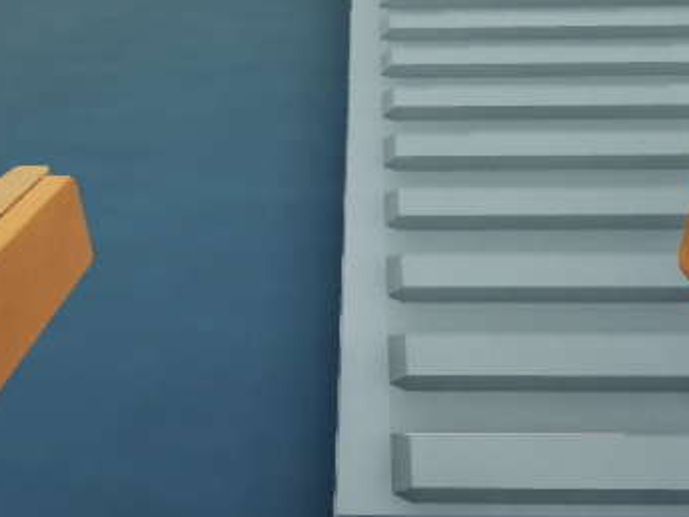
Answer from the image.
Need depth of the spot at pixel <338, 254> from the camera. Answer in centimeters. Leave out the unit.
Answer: 20.1
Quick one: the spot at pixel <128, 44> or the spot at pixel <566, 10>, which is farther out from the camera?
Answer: spot at pixel <128, 44>
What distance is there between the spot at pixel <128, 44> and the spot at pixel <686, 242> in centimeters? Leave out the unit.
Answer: 26.9
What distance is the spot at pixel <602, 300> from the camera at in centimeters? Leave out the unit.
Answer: 14.7
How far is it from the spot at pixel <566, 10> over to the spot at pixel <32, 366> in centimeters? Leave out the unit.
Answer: 22.7
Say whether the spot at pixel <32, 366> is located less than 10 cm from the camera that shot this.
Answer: no
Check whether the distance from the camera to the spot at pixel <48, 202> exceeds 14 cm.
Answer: no
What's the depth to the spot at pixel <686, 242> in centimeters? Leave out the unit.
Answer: 6.9
